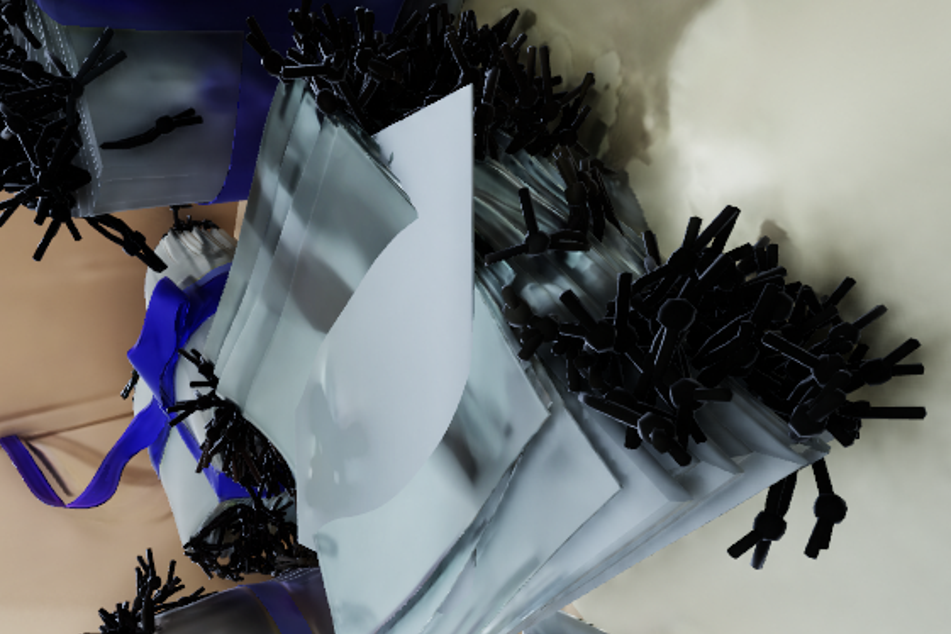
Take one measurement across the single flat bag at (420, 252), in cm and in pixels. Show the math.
Actual size ≈ 18.3 cm
Endpoints: (347, 516), (467, 85)
Size in the image = √((467 − 347)² + (516 − 85)²) = 447 px
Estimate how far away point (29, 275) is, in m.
0.525
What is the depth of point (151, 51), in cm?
28.3
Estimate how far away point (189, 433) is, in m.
0.505
